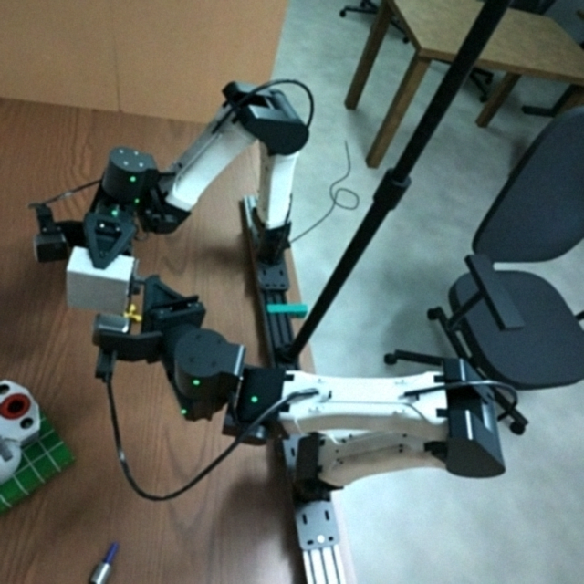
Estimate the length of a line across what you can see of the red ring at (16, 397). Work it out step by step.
True size ≈ 3.6 cm
Edges: (15, 394), (15, 419)
Apparent size = 419 - 394 = 25 px
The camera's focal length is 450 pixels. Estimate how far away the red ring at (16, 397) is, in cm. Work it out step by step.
Depth = focal length * true size / apparent size = 450 * 3.6 / 25 = 64.8 cm
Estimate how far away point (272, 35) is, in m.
1.151
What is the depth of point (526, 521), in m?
1.657
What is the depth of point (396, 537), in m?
1.515
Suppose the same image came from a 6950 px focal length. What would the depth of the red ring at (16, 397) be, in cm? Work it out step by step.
Depth = focal length * true size / apparent size = 6950 * 3.6 / 25 = 1000.8 cm
